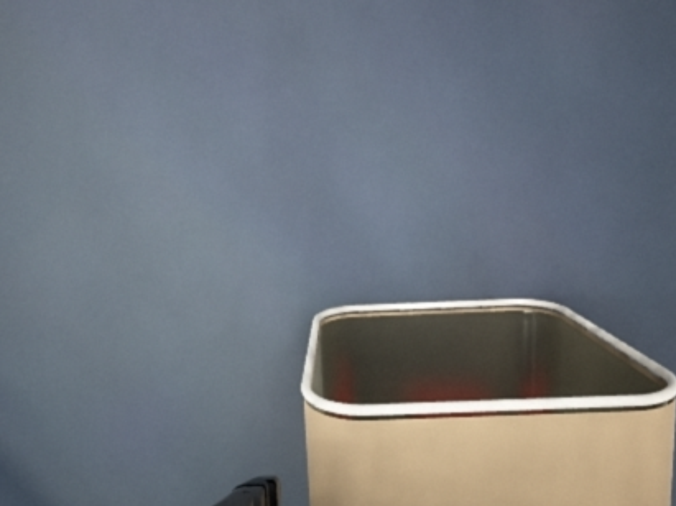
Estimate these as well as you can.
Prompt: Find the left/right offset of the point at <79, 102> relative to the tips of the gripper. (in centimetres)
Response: left by 7.6 cm

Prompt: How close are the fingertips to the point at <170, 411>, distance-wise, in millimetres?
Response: 66 mm

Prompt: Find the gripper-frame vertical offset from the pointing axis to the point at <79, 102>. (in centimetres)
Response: up by 10.5 cm

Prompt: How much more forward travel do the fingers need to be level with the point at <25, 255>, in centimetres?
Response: 3.2 cm

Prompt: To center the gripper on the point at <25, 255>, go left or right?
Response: left

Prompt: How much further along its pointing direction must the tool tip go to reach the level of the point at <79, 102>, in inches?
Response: 1.0 in

